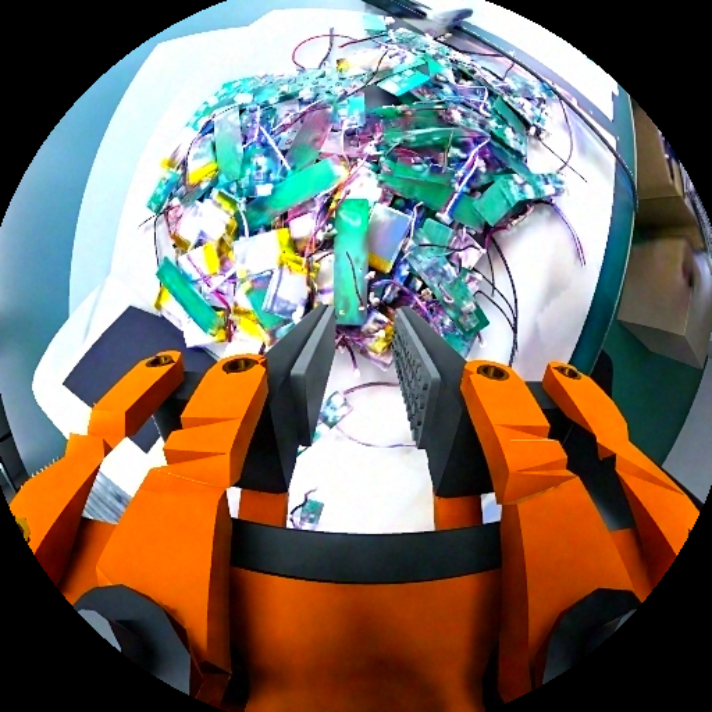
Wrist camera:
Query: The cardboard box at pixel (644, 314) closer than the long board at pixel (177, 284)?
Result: No
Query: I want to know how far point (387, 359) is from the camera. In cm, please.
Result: 15.0cm
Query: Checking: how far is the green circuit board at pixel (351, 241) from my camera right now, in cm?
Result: 12.3cm
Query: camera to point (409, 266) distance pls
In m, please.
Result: 0.135m
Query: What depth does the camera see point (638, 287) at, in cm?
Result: 64.7cm
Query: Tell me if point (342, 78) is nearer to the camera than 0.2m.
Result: Yes
